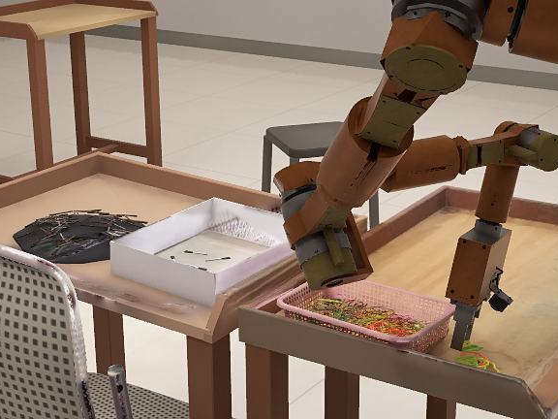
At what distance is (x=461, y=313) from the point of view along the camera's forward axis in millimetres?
1507

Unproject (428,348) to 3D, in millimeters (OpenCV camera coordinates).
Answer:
(211, 196, 1567)

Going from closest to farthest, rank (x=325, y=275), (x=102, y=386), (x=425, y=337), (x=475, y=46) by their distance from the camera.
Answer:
(x=475, y=46) < (x=325, y=275) < (x=425, y=337) < (x=102, y=386)

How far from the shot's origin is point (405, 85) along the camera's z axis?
3.128 ft

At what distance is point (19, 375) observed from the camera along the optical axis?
1.463 meters

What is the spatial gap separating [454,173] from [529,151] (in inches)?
4.09

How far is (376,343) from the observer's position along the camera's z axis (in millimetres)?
1510

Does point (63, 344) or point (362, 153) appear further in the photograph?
point (63, 344)

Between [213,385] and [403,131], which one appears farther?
[213,385]

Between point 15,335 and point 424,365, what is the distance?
53.6cm

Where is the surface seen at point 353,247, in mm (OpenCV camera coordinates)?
(87, 45, 1305)

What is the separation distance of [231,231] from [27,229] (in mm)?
369

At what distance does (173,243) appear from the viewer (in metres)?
1.974

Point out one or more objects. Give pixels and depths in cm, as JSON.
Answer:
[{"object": "pink plastic basket", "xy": [432, 326], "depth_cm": 153.4}]

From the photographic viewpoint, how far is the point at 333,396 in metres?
2.086

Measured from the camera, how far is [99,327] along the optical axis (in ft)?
8.156

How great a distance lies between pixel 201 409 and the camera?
170.0 centimetres

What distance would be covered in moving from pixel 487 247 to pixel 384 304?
281mm
